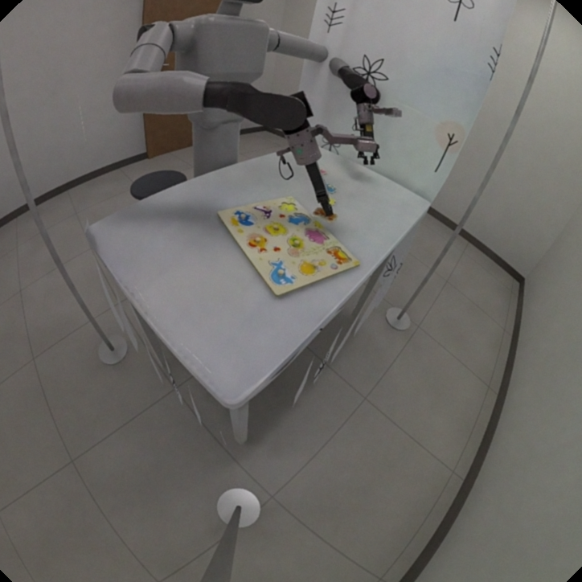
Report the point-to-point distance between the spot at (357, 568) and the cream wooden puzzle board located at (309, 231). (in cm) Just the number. 122.8
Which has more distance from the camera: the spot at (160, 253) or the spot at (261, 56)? spot at (261, 56)
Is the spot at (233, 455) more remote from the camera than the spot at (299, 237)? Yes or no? Yes
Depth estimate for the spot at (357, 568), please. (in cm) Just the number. 64.4
